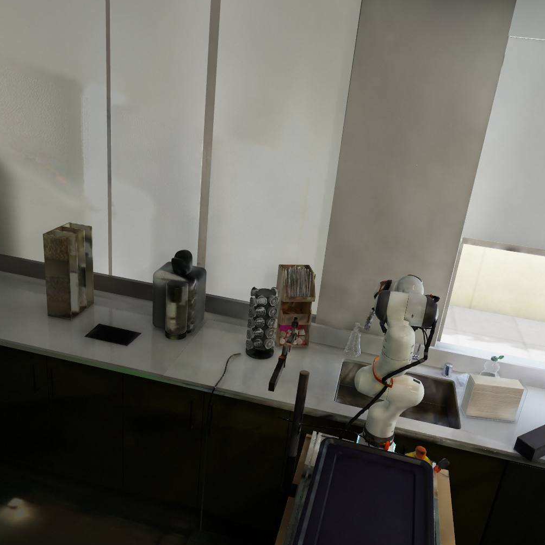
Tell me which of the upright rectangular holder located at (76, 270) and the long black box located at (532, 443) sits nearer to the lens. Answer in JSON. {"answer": "long black box"}
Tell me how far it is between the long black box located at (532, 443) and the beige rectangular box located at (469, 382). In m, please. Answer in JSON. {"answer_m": 0.35}
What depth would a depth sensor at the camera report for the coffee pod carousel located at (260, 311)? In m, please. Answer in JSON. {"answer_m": 2.65}
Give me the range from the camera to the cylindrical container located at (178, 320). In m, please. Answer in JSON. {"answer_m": 2.81}
